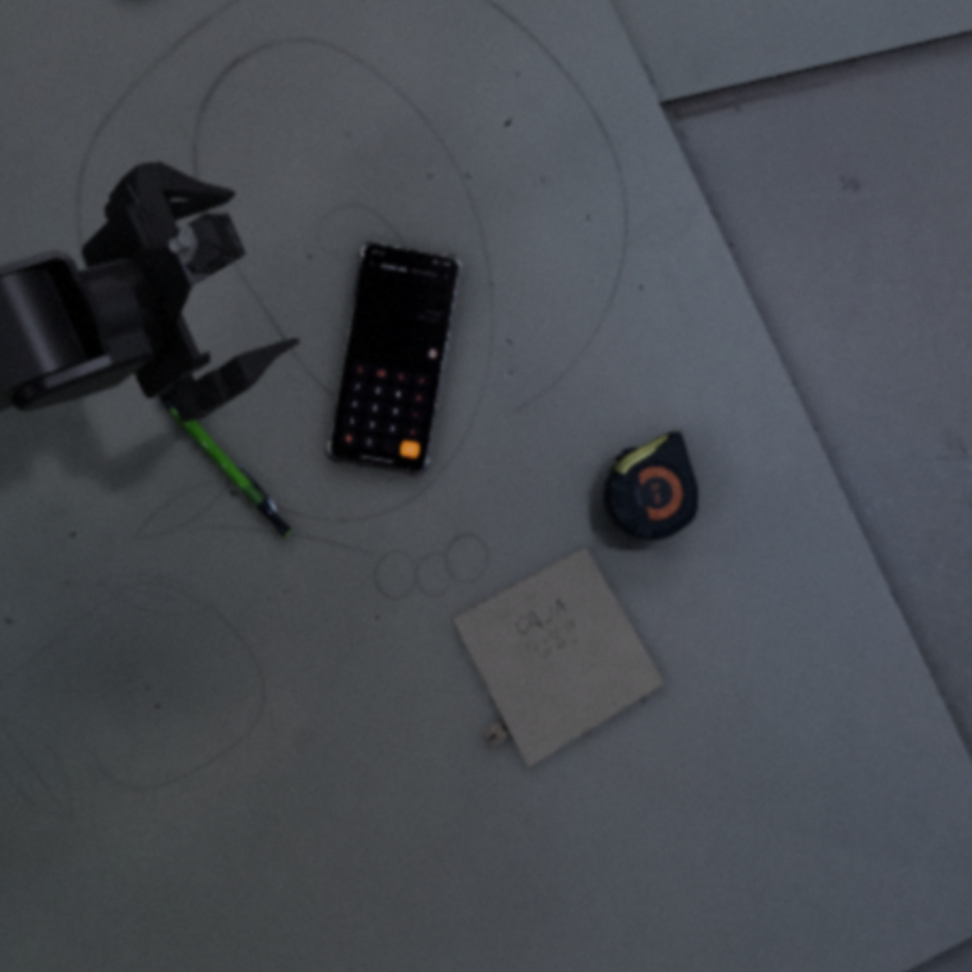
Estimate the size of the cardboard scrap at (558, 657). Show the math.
Real span ≈ 12.0 cm
Opposite edges: (517, 582), (596, 725)
Span in the image = √((596 − 517)² + (725 − 582)²) = 163 px
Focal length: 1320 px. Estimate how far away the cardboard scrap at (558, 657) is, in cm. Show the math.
Depth = focal length × real span ÷ span in the image = 1320 × 12.0 ÷ 163 = 97.2 cm
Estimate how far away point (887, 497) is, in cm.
100.4
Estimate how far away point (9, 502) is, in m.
0.96
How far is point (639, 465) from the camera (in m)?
0.95
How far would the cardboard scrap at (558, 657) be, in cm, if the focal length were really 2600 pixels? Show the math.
Depth = focal length × real span ÷ span in the image = 2600 × 12.0 ÷ 163 = 191.4 cm
